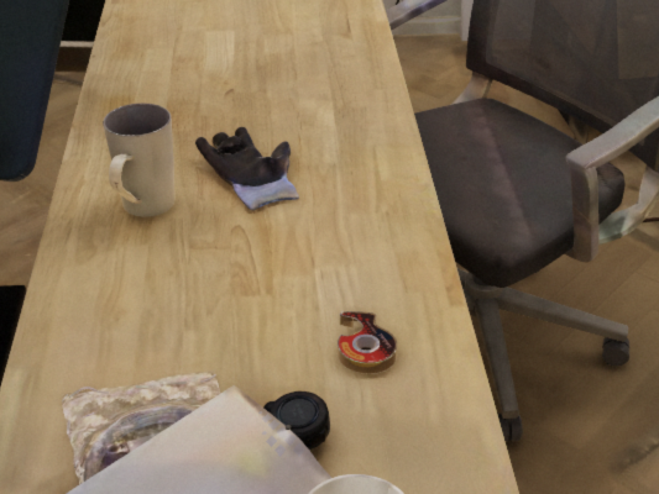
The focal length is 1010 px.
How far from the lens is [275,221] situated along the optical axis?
1302 millimetres

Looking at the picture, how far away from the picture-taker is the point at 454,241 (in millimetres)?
1681

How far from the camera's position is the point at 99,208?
4.361 feet

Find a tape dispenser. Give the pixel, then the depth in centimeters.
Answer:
(377, 353), 108.0 centimeters

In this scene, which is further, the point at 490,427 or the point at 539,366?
the point at 539,366

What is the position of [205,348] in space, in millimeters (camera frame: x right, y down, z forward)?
(-136, 112, 1110)

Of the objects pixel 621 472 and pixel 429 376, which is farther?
pixel 621 472

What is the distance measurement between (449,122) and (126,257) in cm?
89.9

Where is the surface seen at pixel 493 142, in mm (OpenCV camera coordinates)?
(309, -196, 1899)

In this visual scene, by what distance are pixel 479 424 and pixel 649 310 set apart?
1.305 meters

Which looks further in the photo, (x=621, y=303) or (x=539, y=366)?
(x=621, y=303)

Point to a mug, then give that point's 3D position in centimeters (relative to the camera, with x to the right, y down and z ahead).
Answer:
(139, 174), at (-23.8, -9.1, 126.5)

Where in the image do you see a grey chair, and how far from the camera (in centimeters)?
(558, 196), 175.2 centimeters

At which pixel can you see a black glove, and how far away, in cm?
(234, 161), 138.8 cm

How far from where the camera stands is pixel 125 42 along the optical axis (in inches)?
68.06

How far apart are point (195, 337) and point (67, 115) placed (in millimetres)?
1934

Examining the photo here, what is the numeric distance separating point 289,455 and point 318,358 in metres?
0.169

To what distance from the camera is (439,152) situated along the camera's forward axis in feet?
6.138

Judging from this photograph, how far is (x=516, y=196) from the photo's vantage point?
69.01 inches

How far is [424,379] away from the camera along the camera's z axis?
1.069 m

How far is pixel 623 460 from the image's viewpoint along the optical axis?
6.116ft
